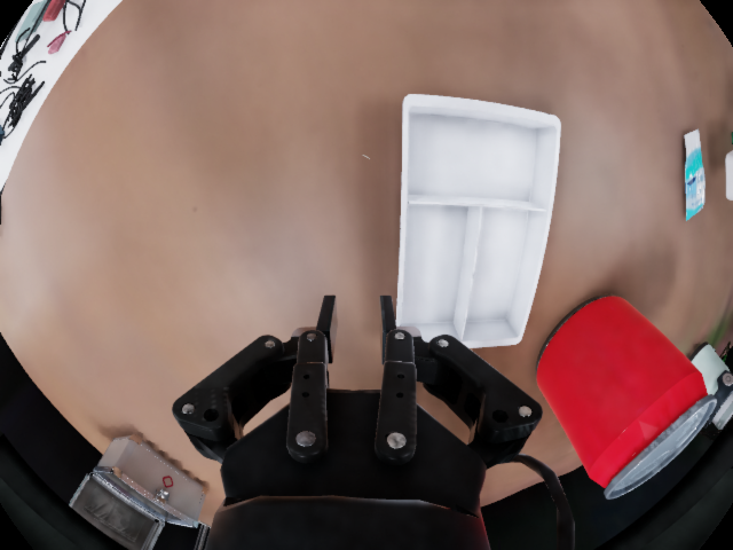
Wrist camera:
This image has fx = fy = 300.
Input: Please verify whether the lens is less than 12 cm from the white tray at column 474, row 283.
(a) No
(b) Yes
Output: a
Input: nearer the camera? the red can at column 645, row 402 or the spot at column 84, row 228
(a) the red can at column 645, row 402
(b) the spot at column 84, row 228
Output: a
Input: Camera-to-spot at column 613, row 187 range?
(a) 6.5 cm
(b) 25.1 cm
(c) 12.8 cm
Output: b
Input: the depth at the spot at column 67, row 270?
(a) 20.5 cm
(b) 14.2 cm
(c) 29.4 cm
Output: c
Input: distance from the red can at column 645, row 402 to the white tray at column 474, row 283?
(a) 12.8 cm
(b) 22.3 cm
(c) 38.6 cm
Output: b
Input: If I drew a straight line from the spot at column 361, row 18 to the spot at column 56, row 313, how long would it be?
(a) 65.2 cm
(b) 41.8 cm
(c) 17.2 cm
(d) 26.9 cm
Output: a
